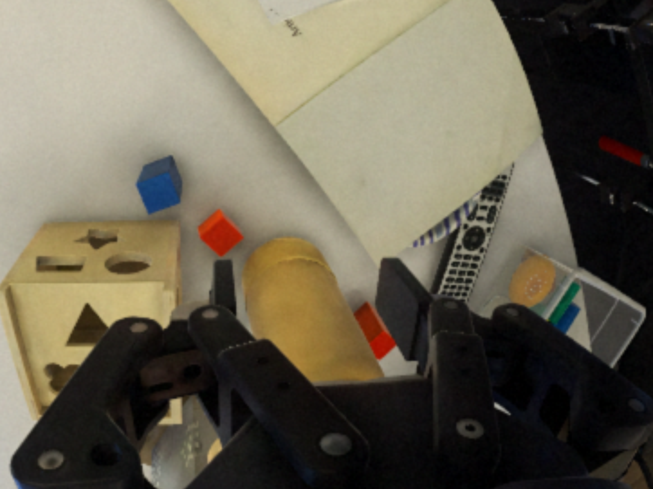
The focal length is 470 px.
measured depth of the blue block near x=156, y=195: 36.7 centimetres
est. distance the blue block near x=156, y=195 to point x=110, y=112: 9.7 centimetres
distance from camera to the cream book near x=377, y=118: 40.4 centimetres
point x=603, y=410 depth (from camera): 9.3 centimetres
which farther point x=444, y=58 or point x=282, y=190: point x=282, y=190
point x=585, y=352-point x=110, y=112 closer to camera: point x=585, y=352
lens-to-point x=332, y=453 distance: 7.0 centimetres
point-to-point distance point x=585, y=352–the cream book near x=377, y=118: 32.4 centimetres
